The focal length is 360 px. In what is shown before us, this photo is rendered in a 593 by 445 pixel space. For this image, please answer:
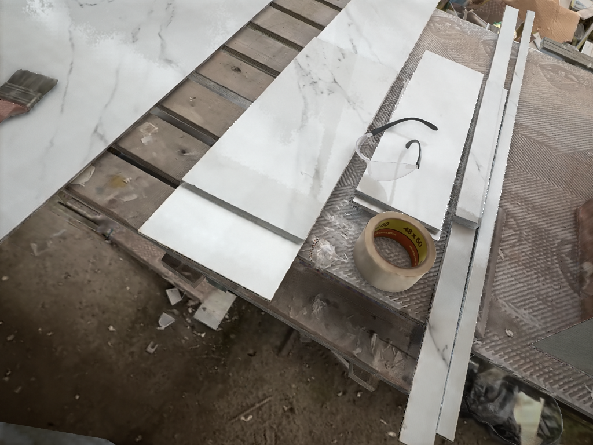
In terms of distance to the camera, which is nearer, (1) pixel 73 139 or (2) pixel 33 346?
(1) pixel 73 139

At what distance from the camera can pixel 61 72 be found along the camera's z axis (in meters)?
0.652

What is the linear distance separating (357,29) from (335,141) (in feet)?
1.316

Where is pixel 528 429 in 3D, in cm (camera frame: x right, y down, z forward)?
(78.2, 69.6, 120.4)

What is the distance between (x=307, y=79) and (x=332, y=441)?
43.65 inches

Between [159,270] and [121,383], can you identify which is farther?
[159,270]

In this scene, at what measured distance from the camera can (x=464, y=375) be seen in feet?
1.454

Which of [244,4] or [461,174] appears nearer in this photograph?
[461,174]

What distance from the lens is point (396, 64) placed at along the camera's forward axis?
792mm

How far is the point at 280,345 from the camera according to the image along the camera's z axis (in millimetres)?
1303

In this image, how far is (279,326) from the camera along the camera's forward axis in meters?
1.338

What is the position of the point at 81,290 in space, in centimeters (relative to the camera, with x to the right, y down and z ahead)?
(-77.4, 24.3, 128.5)

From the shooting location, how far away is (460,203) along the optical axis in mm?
582

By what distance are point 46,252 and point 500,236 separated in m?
1.466

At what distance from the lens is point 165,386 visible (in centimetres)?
118.1

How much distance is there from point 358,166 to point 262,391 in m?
0.927

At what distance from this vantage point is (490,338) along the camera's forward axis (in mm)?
489
